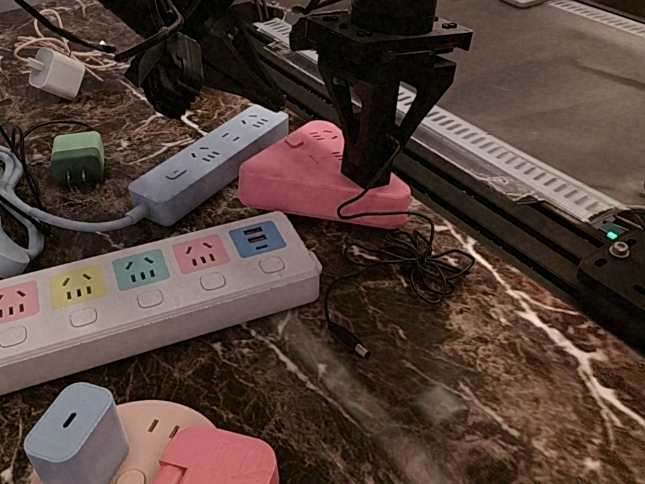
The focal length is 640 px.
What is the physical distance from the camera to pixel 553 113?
2.165 ft

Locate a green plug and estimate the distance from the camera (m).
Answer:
(84,152), 0.563 m

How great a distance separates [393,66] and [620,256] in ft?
0.680

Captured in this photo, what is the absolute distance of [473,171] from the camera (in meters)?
0.577

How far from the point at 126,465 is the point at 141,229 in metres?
0.238

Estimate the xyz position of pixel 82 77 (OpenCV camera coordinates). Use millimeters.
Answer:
(-261, -179, 692)

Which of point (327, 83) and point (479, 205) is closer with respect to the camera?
point (327, 83)

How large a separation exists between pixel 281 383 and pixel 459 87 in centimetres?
44.1

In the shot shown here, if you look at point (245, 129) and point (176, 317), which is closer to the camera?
point (176, 317)

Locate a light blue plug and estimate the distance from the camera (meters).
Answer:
[89, 414], 0.299 meters

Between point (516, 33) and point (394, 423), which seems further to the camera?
point (516, 33)

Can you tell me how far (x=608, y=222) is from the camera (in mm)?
521

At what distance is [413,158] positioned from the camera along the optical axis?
61.5 cm

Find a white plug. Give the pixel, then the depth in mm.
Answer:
(43, 75), 660 mm

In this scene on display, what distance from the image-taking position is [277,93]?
0.481 meters

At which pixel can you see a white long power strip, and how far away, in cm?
(64, 314), 40.4 cm

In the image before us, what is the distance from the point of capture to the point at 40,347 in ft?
1.257

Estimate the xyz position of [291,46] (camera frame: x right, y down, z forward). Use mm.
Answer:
(-25, -158, 514)

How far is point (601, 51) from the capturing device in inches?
30.70

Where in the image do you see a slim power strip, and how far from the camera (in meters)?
(196,162), 0.547 meters

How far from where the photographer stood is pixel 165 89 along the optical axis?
37.6 centimetres

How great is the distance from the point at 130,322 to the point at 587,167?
16.66 inches
